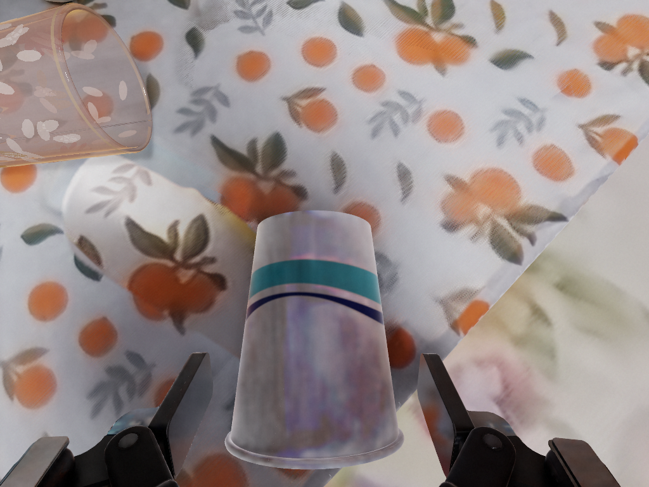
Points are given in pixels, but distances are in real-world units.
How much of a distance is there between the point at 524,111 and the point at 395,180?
0.086m

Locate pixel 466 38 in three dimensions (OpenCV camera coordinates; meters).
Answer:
(0.086, -0.124, 0.204)

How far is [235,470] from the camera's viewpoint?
16.3 centimetres

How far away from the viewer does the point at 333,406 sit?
0.355ft

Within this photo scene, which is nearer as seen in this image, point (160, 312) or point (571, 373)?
point (160, 312)

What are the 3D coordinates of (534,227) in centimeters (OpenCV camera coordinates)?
(11.4, -0.8, 18.2)

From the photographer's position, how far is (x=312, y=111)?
0.647 feet

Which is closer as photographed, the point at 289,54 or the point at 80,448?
the point at 80,448

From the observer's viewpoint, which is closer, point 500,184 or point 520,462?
point 520,462

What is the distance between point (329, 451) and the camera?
104mm

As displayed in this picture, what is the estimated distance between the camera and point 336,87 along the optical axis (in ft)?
0.655

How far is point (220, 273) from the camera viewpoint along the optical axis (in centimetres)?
18.0

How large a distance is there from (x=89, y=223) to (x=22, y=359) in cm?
7.6

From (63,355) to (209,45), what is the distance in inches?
7.60

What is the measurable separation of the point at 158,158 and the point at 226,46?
0.081 meters

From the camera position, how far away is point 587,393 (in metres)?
0.404

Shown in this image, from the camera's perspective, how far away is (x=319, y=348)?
114 mm

